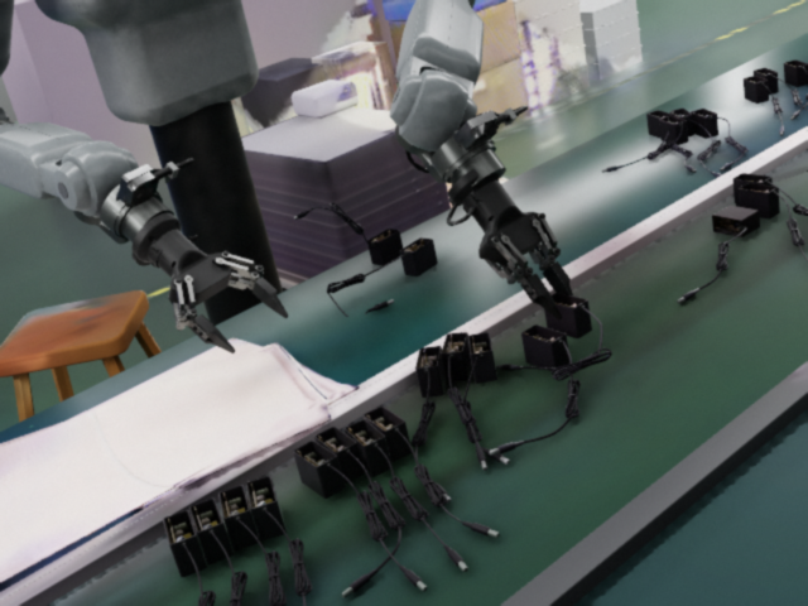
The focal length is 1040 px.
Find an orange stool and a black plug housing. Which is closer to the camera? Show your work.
Orange stool: at (53, 336), depth ≈ 241.5 cm
Black plug housing: at (763, 196), depth ≈ 145.3 cm
Depths: 145.3 < 241.5
Closer to the camera: black plug housing
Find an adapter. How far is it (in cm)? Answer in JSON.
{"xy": [369, 439], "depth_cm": 106.7}
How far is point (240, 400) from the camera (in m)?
1.268
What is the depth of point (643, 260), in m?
1.424
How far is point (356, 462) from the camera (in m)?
1.070
